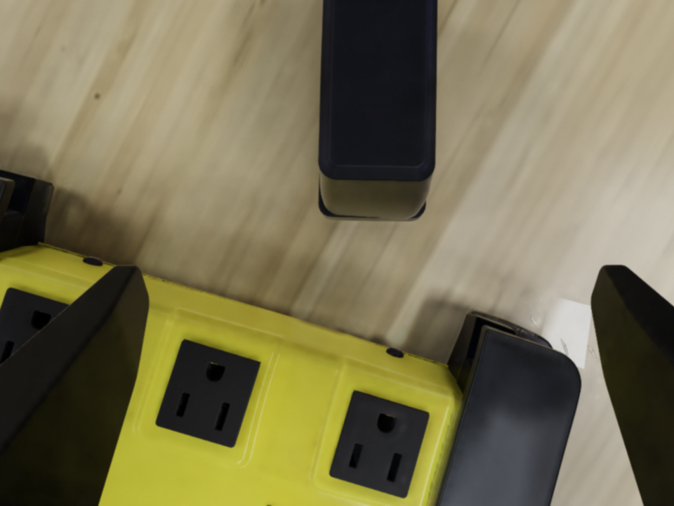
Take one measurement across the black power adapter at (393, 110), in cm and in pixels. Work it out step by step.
Real size ≈ 3.0 cm
Edge pixels: (319, 109), (435, 111)
Size in the image = √((435 - 319)² + (111 - 109)²) = 116 px
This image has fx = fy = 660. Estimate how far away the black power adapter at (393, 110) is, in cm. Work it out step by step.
Depth = focal length · real size / size in the image = 660 · 3.0 / 116 = 17.1 cm
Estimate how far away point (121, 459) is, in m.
0.21
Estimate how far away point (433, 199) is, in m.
0.24
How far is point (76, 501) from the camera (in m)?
0.10
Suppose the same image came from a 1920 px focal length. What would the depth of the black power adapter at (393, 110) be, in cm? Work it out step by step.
Depth = focal length · real size / size in the image = 1920 · 3.0 / 116 = 49.7 cm
